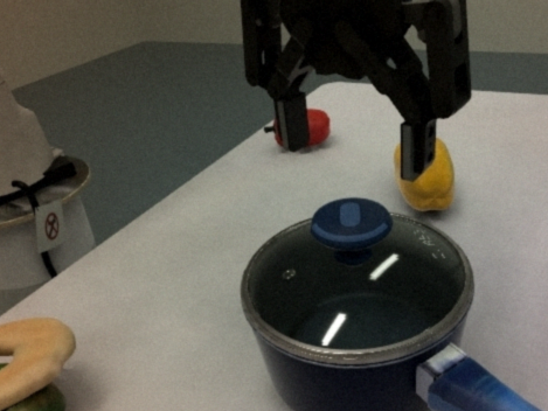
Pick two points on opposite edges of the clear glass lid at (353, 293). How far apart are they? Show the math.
True size ≈ 11.0 cm
Edges: (326, 361), (388, 211)
Size in pixels = √((388 - 326)² + (361 - 211)²) = 162 px
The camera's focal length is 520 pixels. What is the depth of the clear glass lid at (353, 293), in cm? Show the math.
Depth = focal length × true size / size in pixels = 520 × 11.0 / 162 = 35.3 cm
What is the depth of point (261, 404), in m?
0.406
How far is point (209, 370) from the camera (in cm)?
44.1
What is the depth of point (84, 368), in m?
0.457
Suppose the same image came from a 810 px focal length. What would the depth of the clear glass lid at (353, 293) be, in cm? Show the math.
Depth = focal length × true size / size in pixels = 810 × 11.0 / 162 = 55.0 cm
